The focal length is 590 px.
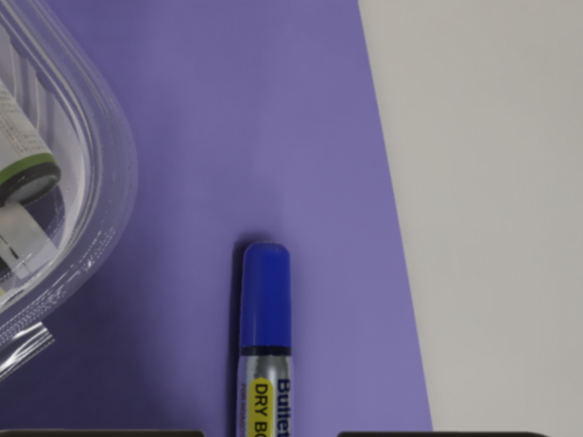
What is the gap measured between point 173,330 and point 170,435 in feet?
0.529

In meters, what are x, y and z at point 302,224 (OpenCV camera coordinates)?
(0.004, 0.002, 0.229)

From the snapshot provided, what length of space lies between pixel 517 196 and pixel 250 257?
0.430 feet

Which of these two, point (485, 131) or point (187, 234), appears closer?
point (187, 234)

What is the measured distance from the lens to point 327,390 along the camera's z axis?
216 mm

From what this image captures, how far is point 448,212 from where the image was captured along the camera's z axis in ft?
0.823

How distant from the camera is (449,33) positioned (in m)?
0.274

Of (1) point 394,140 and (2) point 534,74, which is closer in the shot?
(1) point 394,140

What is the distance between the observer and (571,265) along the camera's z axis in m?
0.262

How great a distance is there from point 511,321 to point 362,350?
70 mm

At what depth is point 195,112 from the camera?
22.8 centimetres

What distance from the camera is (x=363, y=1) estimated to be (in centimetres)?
26.5

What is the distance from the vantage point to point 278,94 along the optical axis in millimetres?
239

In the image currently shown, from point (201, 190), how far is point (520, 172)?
0.144 metres

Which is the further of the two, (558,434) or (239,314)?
(558,434)

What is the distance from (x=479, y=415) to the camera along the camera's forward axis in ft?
0.761

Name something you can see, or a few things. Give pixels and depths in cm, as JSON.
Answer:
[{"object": "marker", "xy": [261, 402], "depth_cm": 18.8}]

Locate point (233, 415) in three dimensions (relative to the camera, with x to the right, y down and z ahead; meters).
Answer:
(-0.020, 0.068, 0.204)
